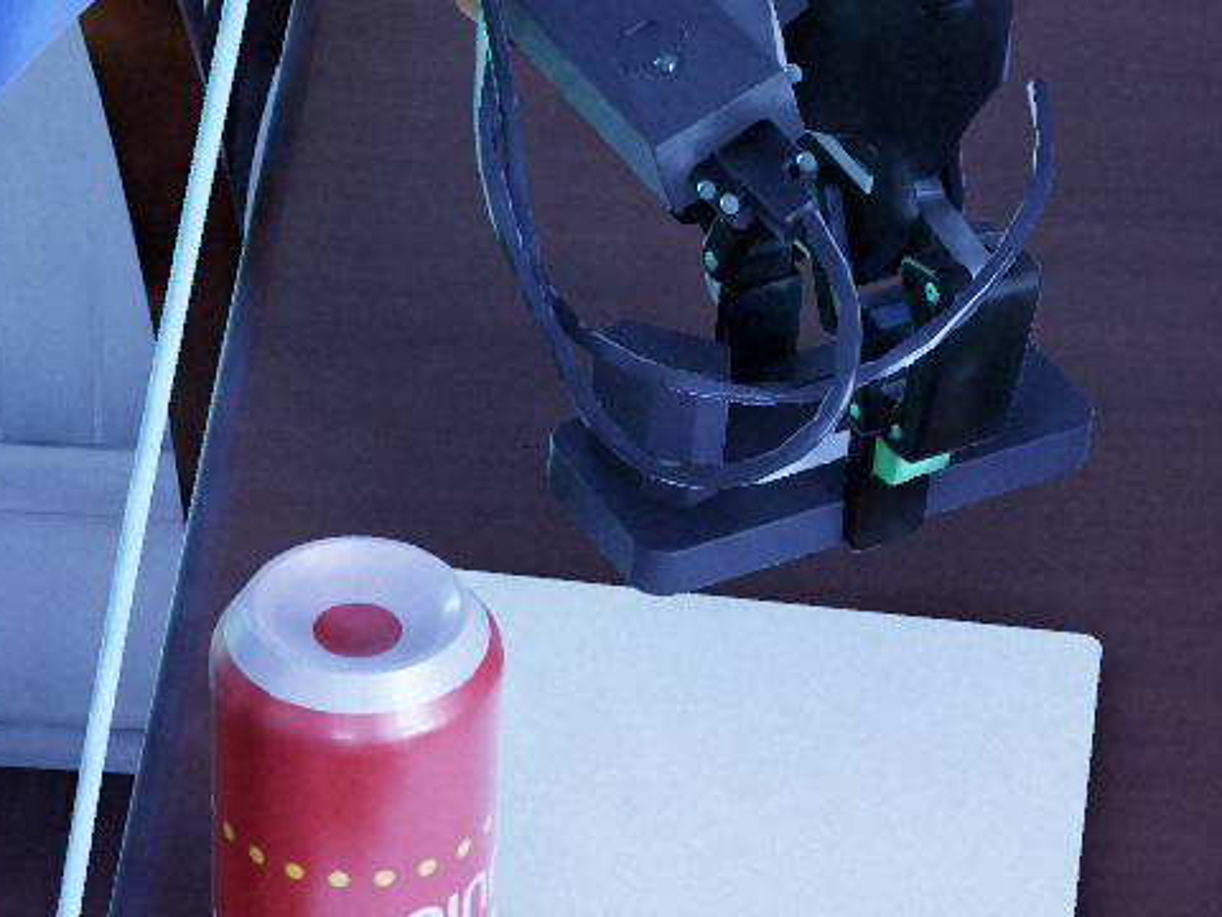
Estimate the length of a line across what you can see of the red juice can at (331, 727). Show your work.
Actual size ~ 6.5 cm
Edges: (211, 727), (501, 727)
Size in the image = 501 - 211 = 290 px
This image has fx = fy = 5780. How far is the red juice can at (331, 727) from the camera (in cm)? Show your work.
Distance = focal length * actual size / size in the image = 5780 * 6.5 / 290 = 129.6 cm
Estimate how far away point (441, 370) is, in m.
1.586
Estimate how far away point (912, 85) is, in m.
1.370
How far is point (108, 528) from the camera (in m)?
2.557
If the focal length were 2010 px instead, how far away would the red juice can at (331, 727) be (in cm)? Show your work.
Distance = focal length * actual size / size in the image = 2010 * 6.5 / 290 = 45.1 cm
